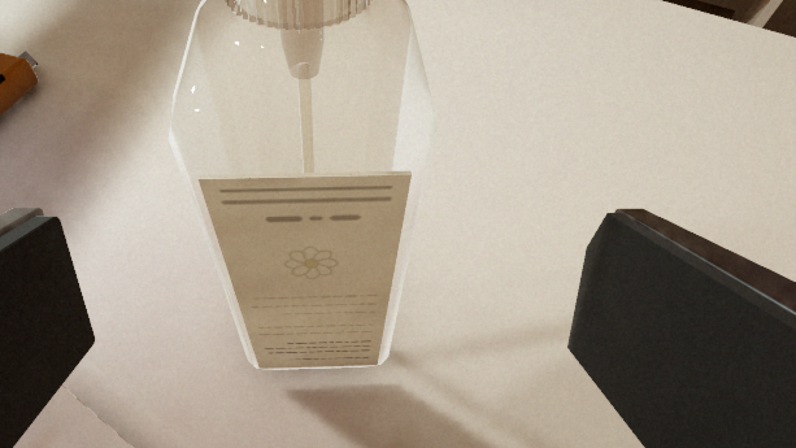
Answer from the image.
Tell me how much farther the gripper must advance to line up with the clear bottle @ <269, 165>. In mm, please.
17 millimeters
What's the spacing between the jaw tips and point <757, 39>?
A) 1747 millimeters B) 610 millimeters C) 361 millimeters D) 1033 millimeters
C)
The clear bottle @ <269, 165> — how much sideways and how much up or down to line up? In mm, please.
11 millimeters left, 15 millimeters up
